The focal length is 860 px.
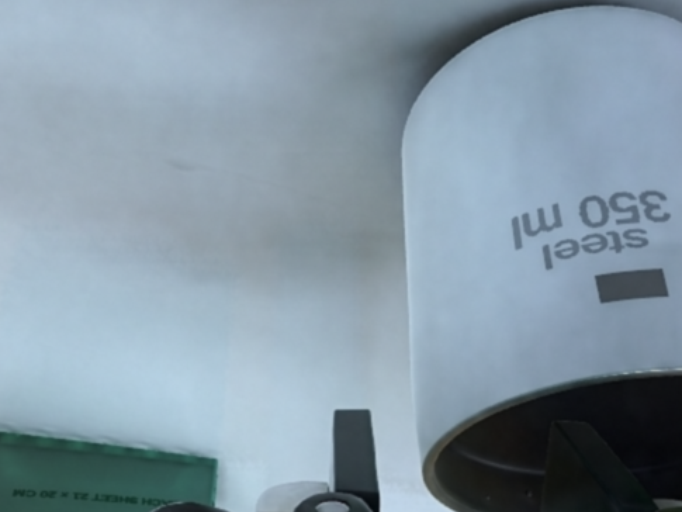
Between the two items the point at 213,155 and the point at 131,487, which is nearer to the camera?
the point at 213,155

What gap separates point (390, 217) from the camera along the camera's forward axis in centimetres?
26.1

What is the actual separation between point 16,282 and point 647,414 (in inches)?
7.98

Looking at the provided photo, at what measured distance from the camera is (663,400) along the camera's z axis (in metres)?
0.216

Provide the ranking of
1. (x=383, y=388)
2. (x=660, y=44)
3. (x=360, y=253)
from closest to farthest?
(x=660, y=44)
(x=360, y=253)
(x=383, y=388)

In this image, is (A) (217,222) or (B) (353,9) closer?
(B) (353,9)

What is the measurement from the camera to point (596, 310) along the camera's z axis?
0.148 metres

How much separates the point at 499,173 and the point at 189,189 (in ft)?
0.352

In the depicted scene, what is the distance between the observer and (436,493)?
7.22 inches

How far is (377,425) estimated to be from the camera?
37.9 centimetres

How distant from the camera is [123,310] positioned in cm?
30.3

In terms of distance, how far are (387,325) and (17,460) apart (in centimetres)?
18.7

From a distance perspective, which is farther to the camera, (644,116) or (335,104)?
(335,104)

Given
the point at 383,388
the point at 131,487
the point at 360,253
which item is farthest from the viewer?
the point at 131,487

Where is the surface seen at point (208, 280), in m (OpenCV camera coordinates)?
(-0.045, 0.008, 0.288)

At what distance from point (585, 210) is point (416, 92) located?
73mm

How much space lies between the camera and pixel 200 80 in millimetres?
216

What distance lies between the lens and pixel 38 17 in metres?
0.200

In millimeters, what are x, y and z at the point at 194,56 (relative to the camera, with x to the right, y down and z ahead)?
(-36, -49, 210)

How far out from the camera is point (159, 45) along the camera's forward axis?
207 mm

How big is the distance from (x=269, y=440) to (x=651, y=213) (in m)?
0.269

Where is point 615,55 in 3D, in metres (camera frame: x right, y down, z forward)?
(0.057, -0.042, 0.182)
